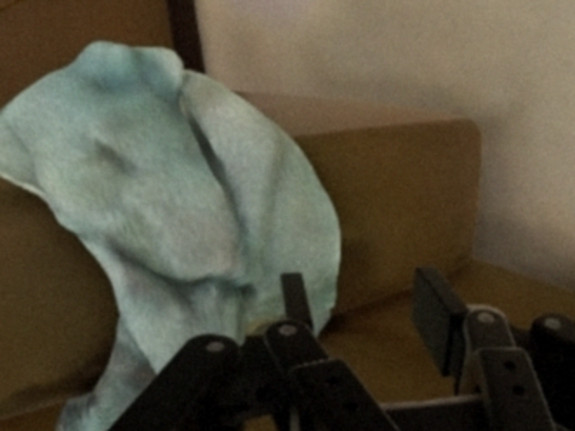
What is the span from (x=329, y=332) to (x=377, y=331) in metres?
0.029

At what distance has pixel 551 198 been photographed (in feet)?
1.096

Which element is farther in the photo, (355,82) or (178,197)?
(355,82)

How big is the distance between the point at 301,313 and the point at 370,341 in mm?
138

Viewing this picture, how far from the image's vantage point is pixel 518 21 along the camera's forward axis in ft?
1.037

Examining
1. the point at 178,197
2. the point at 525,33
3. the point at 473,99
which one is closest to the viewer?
the point at 178,197

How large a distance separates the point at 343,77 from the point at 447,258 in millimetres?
265

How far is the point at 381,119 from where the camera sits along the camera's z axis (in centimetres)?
30.1

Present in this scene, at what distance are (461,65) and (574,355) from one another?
1.030 ft

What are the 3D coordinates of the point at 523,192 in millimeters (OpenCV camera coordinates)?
(180, -22, 355)

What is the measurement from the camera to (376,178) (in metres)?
0.264

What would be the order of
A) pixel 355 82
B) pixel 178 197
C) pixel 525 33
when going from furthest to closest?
pixel 355 82 > pixel 525 33 > pixel 178 197

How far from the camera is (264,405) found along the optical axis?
12.0 cm

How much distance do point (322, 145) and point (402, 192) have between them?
59mm

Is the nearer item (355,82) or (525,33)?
(525,33)

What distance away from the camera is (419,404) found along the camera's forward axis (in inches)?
3.83

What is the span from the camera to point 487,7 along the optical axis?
0.335 meters

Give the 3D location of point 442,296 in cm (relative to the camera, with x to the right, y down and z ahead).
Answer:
(4.7, 2.3, 14.5)

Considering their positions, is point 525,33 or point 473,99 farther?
point 473,99

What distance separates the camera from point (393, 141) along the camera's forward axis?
269 mm

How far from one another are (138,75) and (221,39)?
23.13 inches

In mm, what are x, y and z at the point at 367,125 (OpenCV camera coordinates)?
(44, -50, 275)

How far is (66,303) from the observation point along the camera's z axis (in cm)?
19.3
